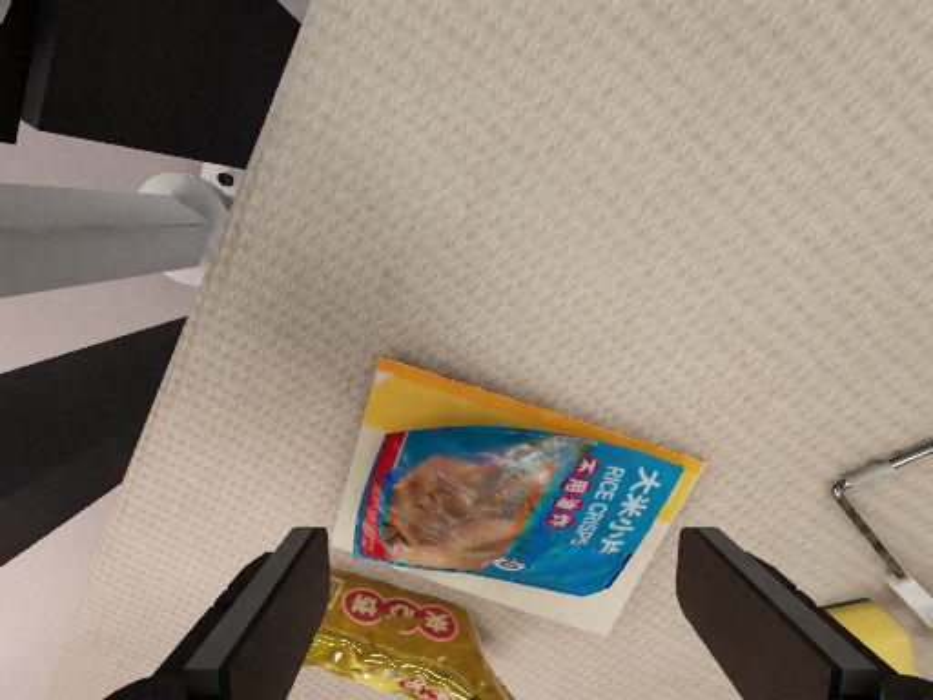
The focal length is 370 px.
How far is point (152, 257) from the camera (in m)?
0.503
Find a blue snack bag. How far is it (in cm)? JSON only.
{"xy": [558, 487], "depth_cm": 21.9}
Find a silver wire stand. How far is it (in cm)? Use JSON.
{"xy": [873, 469], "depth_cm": 22.1}
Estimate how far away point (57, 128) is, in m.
0.216
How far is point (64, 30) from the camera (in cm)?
19.3
